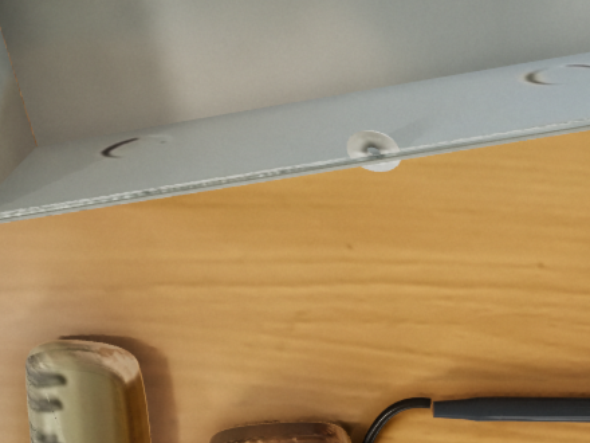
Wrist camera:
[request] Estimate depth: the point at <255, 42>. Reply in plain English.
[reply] From where the picture was taken, the point at <255, 42> is about 10.8 in away.
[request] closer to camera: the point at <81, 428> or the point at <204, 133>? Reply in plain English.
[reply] Between the point at <204, 133> and the point at <81, 428>, the nearer to the camera turns out to be the point at <204, 133>.
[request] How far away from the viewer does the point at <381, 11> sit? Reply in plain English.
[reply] The camera is separated from the point at <381, 11> by 10.6 in.
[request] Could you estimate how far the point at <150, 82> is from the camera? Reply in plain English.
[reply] In camera coordinates, the point at <150, 82> has a depth of 11.1 in.
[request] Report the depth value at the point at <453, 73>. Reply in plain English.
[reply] The point at <453, 73> is at a depth of 10.8 in.
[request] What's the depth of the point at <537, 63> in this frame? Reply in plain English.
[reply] Looking through the camera, the point at <537, 63> is about 10.5 in away.
